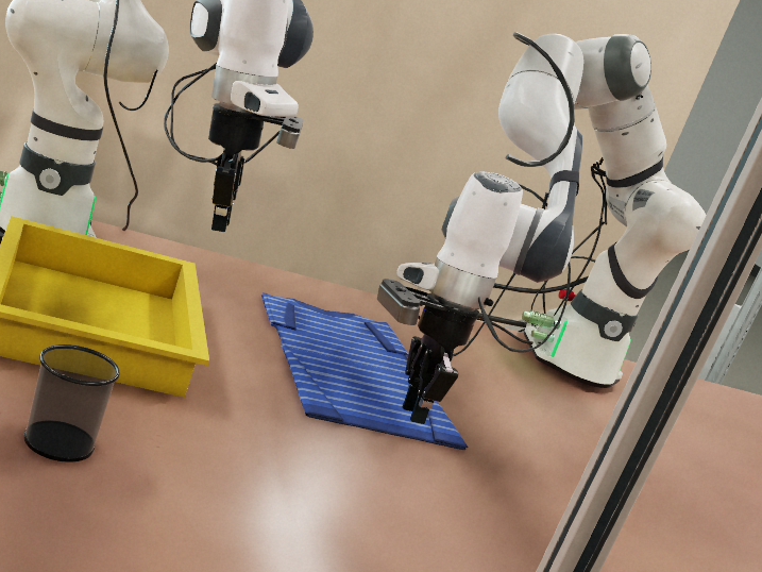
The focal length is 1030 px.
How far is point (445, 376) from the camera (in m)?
1.42
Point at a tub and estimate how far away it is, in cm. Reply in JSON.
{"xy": [54, 293], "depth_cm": 155.2}
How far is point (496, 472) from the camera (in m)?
1.49
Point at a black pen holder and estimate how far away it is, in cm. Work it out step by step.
Pixel: (72, 436)
Opposite edges: (60, 461), (83, 346)
Apparent size = √((83 - 60)² + (461 - 346)²) = 117 px
Actual size ≈ 13.3 cm
Depth = focal length × actual size / apparent size = 1030 × 13.3 / 117 = 117.1 cm
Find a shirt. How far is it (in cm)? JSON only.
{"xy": [333, 374], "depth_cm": 161.1}
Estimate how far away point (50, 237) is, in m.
1.62
